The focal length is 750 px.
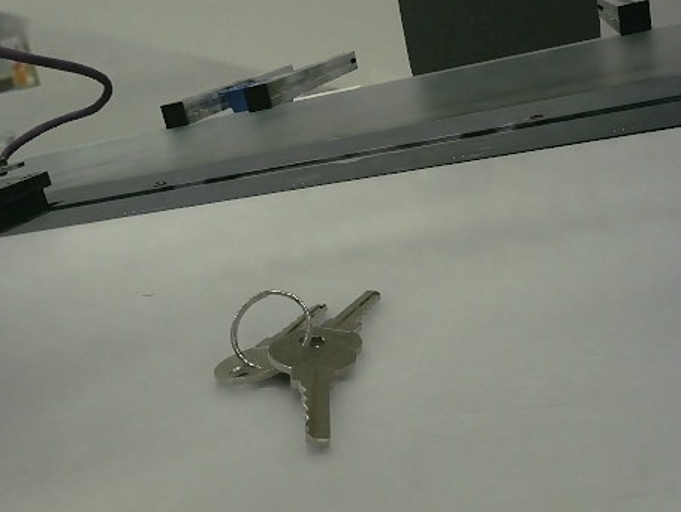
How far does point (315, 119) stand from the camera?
0.679 meters

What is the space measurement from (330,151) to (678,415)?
0.365 meters

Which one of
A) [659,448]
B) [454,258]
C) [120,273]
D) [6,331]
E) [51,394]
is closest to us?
[659,448]

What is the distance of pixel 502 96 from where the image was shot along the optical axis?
0.542 meters

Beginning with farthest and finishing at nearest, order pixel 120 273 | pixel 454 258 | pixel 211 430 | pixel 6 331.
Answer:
pixel 120 273 → pixel 6 331 → pixel 454 258 → pixel 211 430

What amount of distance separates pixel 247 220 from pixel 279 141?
0.249m

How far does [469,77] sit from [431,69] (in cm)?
117.5

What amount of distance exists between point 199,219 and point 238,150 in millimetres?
223

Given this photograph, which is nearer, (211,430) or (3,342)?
(211,430)

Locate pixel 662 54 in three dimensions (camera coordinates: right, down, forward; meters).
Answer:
(0.241, -0.151, 0.565)

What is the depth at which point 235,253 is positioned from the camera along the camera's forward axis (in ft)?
0.954

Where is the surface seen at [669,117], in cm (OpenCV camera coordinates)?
(15.6, -6.6, 35.8)

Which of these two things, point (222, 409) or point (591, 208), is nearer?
point (222, 409)

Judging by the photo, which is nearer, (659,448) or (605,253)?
(659,448)

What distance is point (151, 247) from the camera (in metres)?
0.333

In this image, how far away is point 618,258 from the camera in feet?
0.651

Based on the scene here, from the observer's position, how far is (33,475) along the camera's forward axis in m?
0.153

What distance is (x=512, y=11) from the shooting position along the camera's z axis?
181.2 cm

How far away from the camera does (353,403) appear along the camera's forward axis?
153mm

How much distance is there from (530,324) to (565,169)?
0.150 meters

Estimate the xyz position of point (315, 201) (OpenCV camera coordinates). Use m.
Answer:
(-0.012, -0.026, 0.352)

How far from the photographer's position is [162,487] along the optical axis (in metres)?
0.138

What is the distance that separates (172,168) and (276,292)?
414 mm
